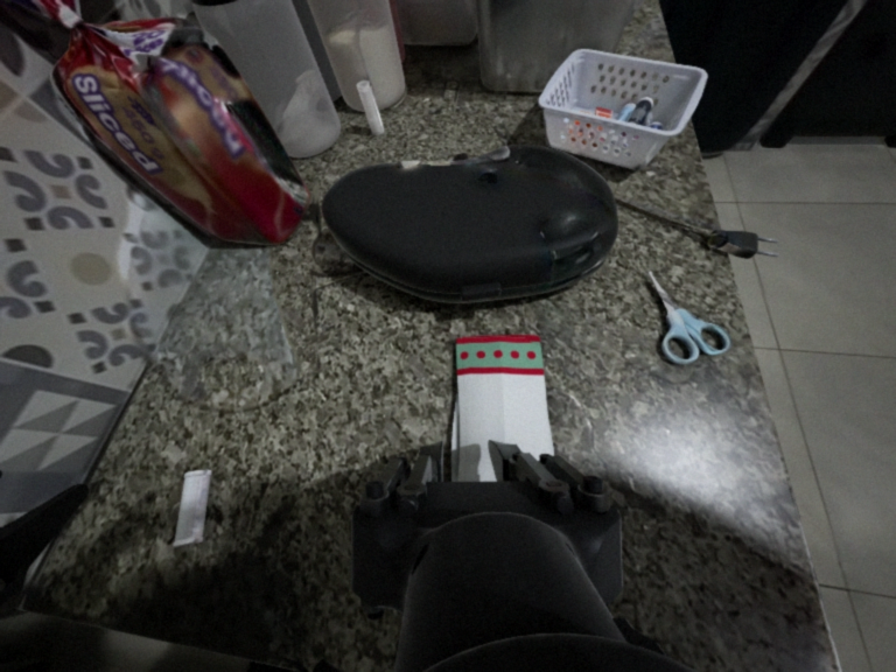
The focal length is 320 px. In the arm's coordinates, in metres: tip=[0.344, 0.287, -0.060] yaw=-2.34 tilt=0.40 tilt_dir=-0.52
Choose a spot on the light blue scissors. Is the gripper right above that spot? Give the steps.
Light blue scissors: at (674, 320)
Spot straight below the gripper: (467, 447)
Offset right in the image ≈ 0.186 m
Offset up in the image ≈ 0.102 m
Image right, in the arm's axes = (cos(yaw), sin(yaw)) = (cos(-2.34), sin(-2.34)) = (-0.696, -0.718)
Image up, in the arm's axes = (-sin(yaw), cos(yaw)) = (0.718, -0.696)
Move = offset right × image right + offset up × image up = 0.186 × (-0.696, -0.718) + 0.102 × (0.718, -0.696) = (-0.056, -0.205) m
Target = tip + move = (0.344, 0.287) + (-0.056, -0.205) = (0.288, 0.082) m
Distance to move = √((-0.056)² + (-0.205)²) = 0.213 m
Lined up (within 0.02 m)? 0.213 ≥ 0.02, so no
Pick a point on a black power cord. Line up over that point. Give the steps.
Black power cord: at (720, 239)
Spot straight below the gripper: (467, 447)
Offset right in the image ≈ 0.251 m
Offset up in the image ≈ 0.183 m
Image right, in the arm's axes = (cos(yaw), sin(yaw)) = (cos(-2.34), sin(-2.34)) = (-0.696, -0.718)
Image up, in the arm's axes = (-sin(yaw), cos(yaw)) = (0.718, -0.696)
Move = offset right × image right + offset up × image up = 0.251 × (-0.696, -0.718) + 0.183 × (0.718, -0.696) = (-0.043, -0.308) m
Target = tip + move = (0.344, 0.287) + (-0.043, -0.308) = (0.301, -0.021) m
Distance to move = √((-0.043)² + (-0.308)²) = 0.311 m
Lined up before the move (within 0.02 m)? 0.311 ≥ 0.02, so no
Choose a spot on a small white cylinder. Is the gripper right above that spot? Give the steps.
Small white cylinder: at (366, 100)
Spot straight below the gripper: (467, 447)
Offset right in the image ≈ -0.108 m
Offset up in the image ≈ 0.419 m
Image right, in the arm's axes = (cos(yaw), sin(yaw)) = (cos(-2.34), sin(-2.34)) = (-0.696, -0.718)
Image up, in the arm's axes = (-sin(yaw), cos(yaw)) = (0.718, -0.696)
Move = offset right × image right + offset up × image up = -0.108 × (-0.696, -0.718) + 0.419 × (0.718, -0.696) = (0.376, -0.214) m
Target = tip + move = (0.344, 0.287) + (0.376, -0.214) = (0.720, 0.073) m
Distance to move = √(0.376² + (-0.214)²) = 0.433 m
Lined up (within 0.02 m)? 0.433 ≥ 0.02, so no
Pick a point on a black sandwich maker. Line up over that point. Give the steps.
Black sandwich maker: at (519, 245)
Spot straight below the gripper: (467, 447)
Offset right in the image ≈ 0.051 m
Offset up in the image ≈ 0.147 m
Image right, in the arm's axes = (cos(yaw), sin(yaw)) = (cos(-2.34), sin(-2.34)) = (-0.696, -0.718)
Image up, in the arm's axes = (-sin(yaw), cos(yaw)) = (0.718, -0.696)
Move = offset right × image right + offset up × image up = 0.051 × (-0.696, -0.718) + 0.147 × (0.718, -0.696) = (0.070, -0.139) m
Target = tip + move = (0.344, 0.287) + (0.070, -0.139) = (0.414, 0.148) m
Distance to move = √(0.070² + (-0.139)²) = 0.156 m
Lined up before the move (within 0.02 m)? 0.156 ≥ 0.02, so no
